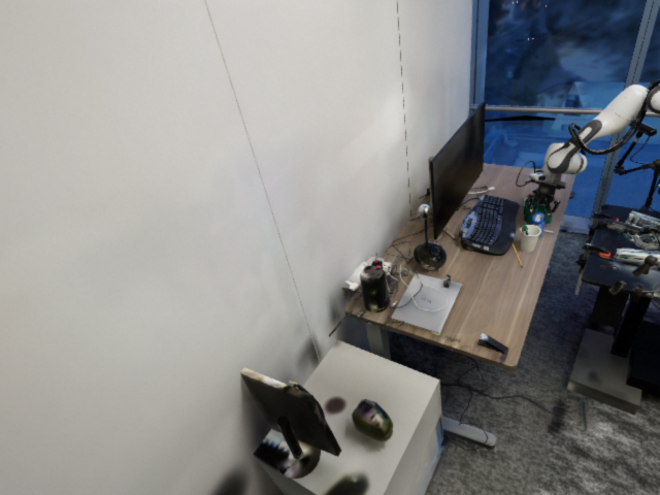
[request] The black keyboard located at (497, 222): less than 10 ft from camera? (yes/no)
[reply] yes
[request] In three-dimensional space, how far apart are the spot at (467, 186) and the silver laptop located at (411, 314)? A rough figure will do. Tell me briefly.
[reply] Looks like 3 ft.
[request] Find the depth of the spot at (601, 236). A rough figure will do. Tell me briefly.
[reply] Roughly 6 ft from the viewpoint.
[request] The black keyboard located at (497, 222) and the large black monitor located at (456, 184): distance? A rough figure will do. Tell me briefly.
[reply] The distance is about 1 ft.
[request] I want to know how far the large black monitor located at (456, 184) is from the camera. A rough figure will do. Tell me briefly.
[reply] Roughly 7 ft.
